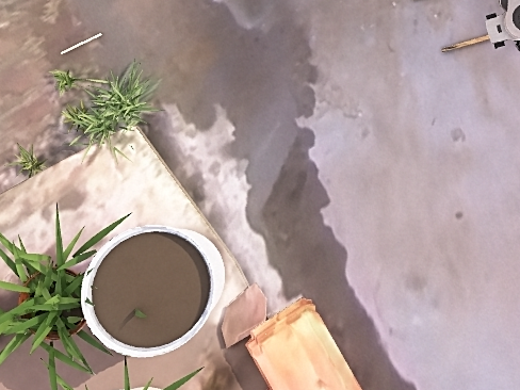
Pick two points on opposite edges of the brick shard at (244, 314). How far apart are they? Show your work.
Physical span ≈ 14.8 cm
Opposite edges: (222, 333), (265, 297)
Span in pixels = √((265 − 222)² + (333 − 297)²) = 56 px
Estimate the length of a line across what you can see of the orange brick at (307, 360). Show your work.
Physical span ≈ 21.8 cm
Opposite edges: (267, 384), (336, 345)
Span in pixels = √((336 − 267)² + (384 − 345)²) = 79 px
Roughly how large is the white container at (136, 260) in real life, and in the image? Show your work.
Physical span ≈ 34.4 cm
Opposite edges: (111, 349), (187, 229)
Span in pixels = √((187 − 111)² + (349 − 229)²) = 142 px
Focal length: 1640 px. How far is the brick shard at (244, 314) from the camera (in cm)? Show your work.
Depth = focal length × physical span / span in pixels = 1640 × 14.8 / 56 = 433.4 cm
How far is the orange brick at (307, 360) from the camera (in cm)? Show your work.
Depth = focal length × physical span / span in pixels = 1640 × 21.8 / 79 = 452.6 cm
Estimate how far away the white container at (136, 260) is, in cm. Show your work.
Depth = focal length × physical span / span in pixels = 1640 × 34.4 / 142 = 397.3 cm
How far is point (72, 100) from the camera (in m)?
4.470
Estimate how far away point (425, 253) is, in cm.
443.2
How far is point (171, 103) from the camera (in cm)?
447.0
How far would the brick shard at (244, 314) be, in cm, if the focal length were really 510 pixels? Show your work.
Depth = focal length × physical span / span in pixels = 510 × 14.8 / 56 = 134.8 cm
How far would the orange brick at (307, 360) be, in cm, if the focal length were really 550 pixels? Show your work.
Depth = focal length × physical span / span in pixels = 550 × 21.8 / 79 = 151.8 cm
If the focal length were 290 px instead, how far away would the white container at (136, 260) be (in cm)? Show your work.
Depth = focal length × physical span / span in pixels = 290 × 34.4 / 142 = 70.3 cm
